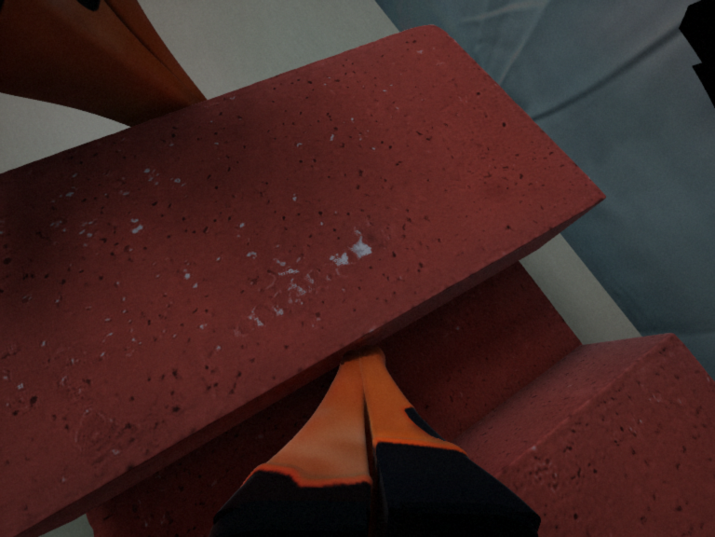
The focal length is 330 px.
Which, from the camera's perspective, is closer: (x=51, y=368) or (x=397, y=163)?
(x=51, y=368)

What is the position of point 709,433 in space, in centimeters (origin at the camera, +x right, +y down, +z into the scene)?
(12.8, 6.0, 11.9)

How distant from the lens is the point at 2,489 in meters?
0.087

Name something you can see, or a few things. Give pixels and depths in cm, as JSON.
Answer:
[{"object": "red brick", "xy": [303, 172], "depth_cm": 12.7}]

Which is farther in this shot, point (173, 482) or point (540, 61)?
point (540, 61)

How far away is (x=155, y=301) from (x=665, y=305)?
0.330m

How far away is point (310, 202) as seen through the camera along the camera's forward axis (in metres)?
0.122

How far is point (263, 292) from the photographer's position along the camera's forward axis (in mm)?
109

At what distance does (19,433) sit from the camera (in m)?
0.092

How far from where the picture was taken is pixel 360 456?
0.204 feet

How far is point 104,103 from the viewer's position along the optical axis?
0.433ft

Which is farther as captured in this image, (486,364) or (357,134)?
(486,364)

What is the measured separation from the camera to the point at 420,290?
11.1 cm

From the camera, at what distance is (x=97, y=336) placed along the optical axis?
102 millimetres

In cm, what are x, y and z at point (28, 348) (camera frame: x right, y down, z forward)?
(-10.1, 2.4, 10.0)

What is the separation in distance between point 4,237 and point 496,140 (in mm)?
187

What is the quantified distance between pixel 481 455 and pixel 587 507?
3.4 cm

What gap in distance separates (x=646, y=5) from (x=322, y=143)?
0.203 meters
